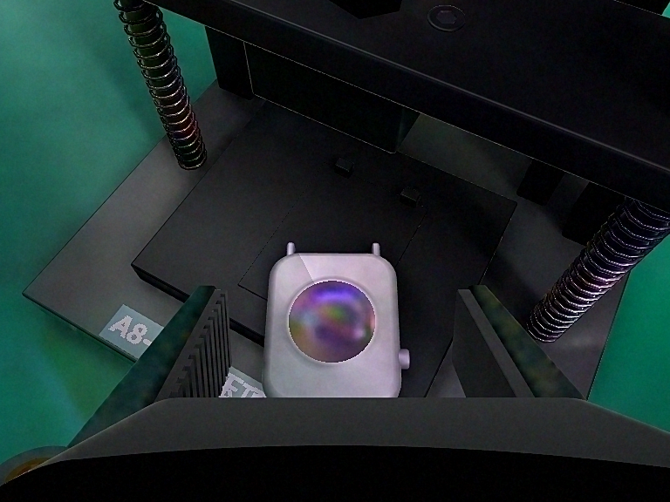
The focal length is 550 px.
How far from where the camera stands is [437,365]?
15.8cm

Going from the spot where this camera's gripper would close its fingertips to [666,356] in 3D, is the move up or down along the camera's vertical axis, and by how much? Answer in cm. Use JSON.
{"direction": "down", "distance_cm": 1.9}

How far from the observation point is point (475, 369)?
0.12 meters

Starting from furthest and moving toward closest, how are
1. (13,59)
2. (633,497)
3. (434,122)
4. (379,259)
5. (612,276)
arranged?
(13,59)
(434,122)
(379,259)
(612,276)
(633,497)

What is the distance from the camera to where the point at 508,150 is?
0.21 meters

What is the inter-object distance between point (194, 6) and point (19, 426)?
0.15 metres

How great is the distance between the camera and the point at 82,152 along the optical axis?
0.761 feet

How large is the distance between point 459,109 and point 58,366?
161mm

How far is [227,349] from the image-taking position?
13.4 cm

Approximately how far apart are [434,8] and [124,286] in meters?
0.13

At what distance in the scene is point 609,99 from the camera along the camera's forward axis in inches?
3.68

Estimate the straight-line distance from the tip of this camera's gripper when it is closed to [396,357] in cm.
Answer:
2.0

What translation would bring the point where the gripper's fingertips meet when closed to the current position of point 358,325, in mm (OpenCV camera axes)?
(5, 3, 9)

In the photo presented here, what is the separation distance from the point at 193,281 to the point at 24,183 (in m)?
0.10

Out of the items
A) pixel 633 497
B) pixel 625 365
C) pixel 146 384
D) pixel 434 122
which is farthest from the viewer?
pixel 434 122

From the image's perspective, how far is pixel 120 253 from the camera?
187mm

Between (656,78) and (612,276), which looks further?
(612,276)

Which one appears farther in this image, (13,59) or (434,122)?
(13,59)

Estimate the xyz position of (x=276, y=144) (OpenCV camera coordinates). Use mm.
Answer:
(-21, -38, 197)

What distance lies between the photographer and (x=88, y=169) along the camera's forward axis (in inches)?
8.97

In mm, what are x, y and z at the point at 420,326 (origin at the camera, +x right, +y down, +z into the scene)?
(26, 22, 163)

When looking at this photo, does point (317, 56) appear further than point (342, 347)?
No

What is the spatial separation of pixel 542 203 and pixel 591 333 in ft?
0.16

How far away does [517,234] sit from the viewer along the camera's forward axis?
19.1 centimetres

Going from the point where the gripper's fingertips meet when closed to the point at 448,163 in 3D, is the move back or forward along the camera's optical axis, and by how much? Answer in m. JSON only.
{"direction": "forward", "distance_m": 0.063}

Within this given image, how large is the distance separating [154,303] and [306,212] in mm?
58

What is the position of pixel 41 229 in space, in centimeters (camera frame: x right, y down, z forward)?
(-11.4, -0.8, 21.4)
